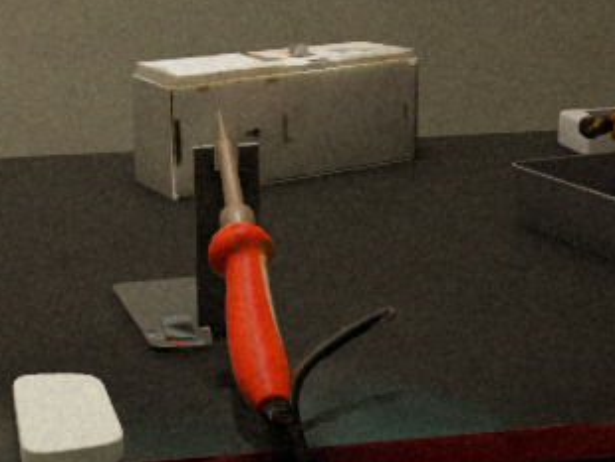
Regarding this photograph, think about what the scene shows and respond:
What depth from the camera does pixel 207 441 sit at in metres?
0.545

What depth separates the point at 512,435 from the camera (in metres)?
0.558

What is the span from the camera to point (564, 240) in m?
0.833

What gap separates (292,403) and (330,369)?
0.086 m

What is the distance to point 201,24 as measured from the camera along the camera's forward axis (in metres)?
2.085

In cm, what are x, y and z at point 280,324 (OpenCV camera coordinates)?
(-1.4, 4.8, 68.7)

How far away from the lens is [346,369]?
624 millimetres

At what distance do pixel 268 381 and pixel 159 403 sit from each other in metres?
0.070

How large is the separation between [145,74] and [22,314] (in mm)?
309

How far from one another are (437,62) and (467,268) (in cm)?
144.0

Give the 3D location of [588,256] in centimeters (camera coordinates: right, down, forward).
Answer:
(16.6, 1.5, 80.7)

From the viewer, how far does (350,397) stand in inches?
23.27

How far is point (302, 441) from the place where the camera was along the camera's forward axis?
0.520 metres

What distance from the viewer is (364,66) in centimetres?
102.6
